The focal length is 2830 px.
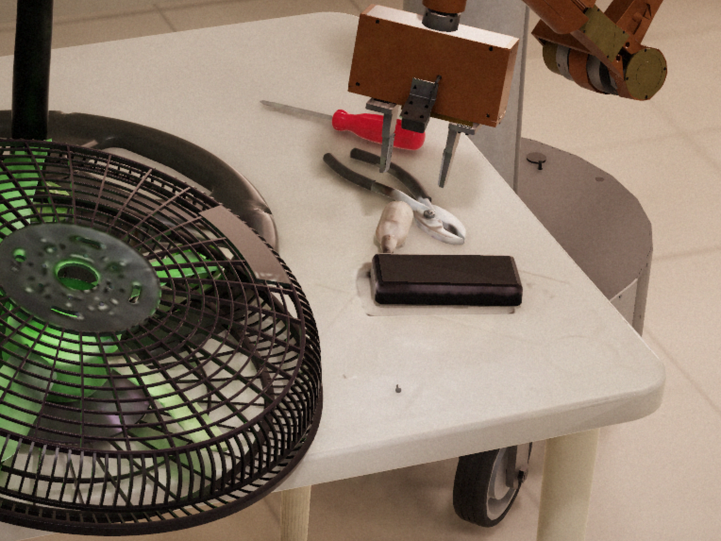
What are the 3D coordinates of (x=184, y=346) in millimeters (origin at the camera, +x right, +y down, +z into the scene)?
(-169, 73, 2715)

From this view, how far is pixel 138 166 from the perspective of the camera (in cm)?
275.7

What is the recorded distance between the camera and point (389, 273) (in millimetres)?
2814

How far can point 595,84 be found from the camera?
3016mm

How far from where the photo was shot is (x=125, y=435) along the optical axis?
2443 mm

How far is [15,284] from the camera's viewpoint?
254.2 cm

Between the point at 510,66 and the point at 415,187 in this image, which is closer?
the point at 510,66

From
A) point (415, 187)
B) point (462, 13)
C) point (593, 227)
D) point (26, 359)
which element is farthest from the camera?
point (593, 227)

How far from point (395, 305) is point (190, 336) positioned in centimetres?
32.4

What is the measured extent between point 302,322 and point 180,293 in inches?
4.72

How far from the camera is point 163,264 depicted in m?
2.623

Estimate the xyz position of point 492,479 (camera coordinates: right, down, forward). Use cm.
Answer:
(17.3, 27.4, 372.2)

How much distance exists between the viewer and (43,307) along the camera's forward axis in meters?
2.528

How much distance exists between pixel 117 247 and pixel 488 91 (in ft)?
1.389

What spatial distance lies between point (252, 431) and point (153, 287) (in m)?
0.181

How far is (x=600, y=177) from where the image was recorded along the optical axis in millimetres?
3938
